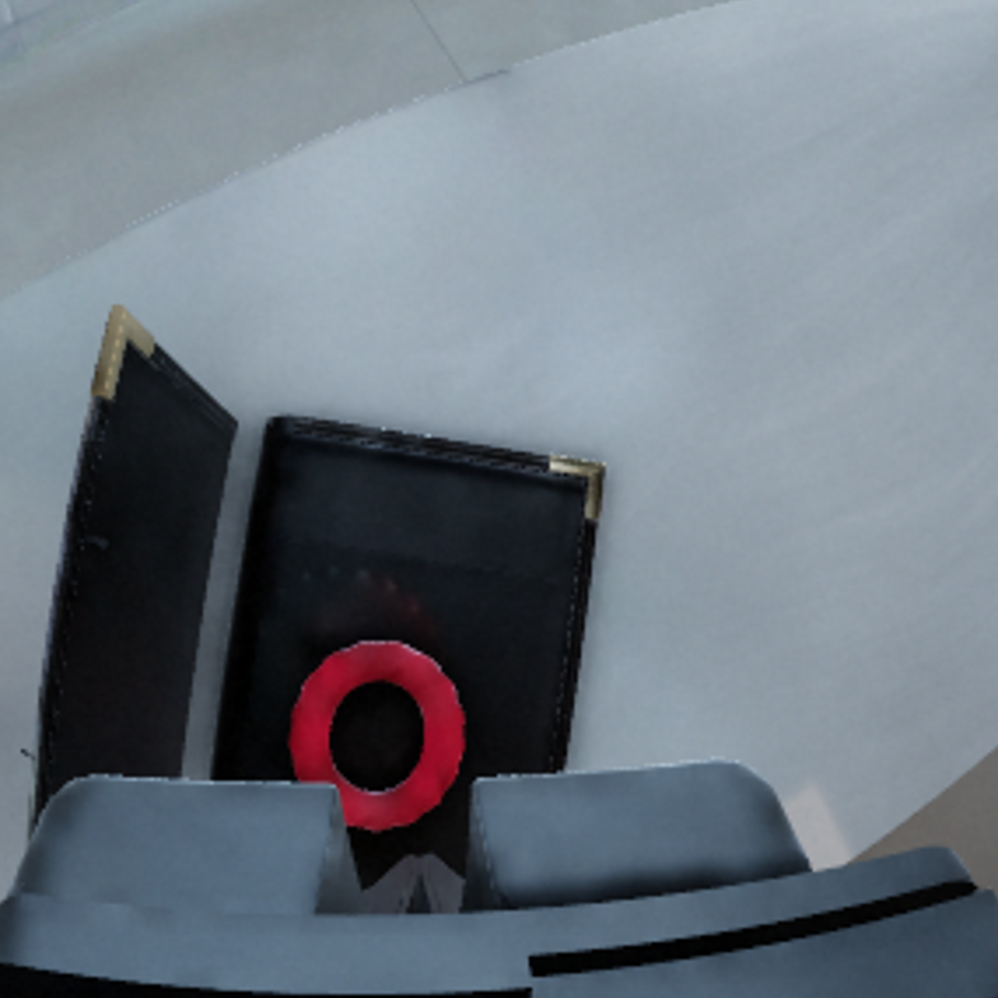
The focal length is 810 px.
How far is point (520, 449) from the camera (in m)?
0.366
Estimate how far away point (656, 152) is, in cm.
39.4
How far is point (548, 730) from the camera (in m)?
0.344
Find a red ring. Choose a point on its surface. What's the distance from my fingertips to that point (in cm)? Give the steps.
Where the fingertips would meet: at (419, 870), depth: about 14.9 cm
Red ring: at (432, 709), depth: about 32.7 cm
Ahead = object depth - fingertip depth = 32.7 - 14.9 = 17.8 cm
Right of the fingertips: about -0.2 cm
Down from the fingertips: about 1.6 cm
Distance = sqrt(ahead^2 + right^2 + down^2) = sqrt(17.8^2 + (-0.2)^2 + 1.6^2) = 17.9 cm
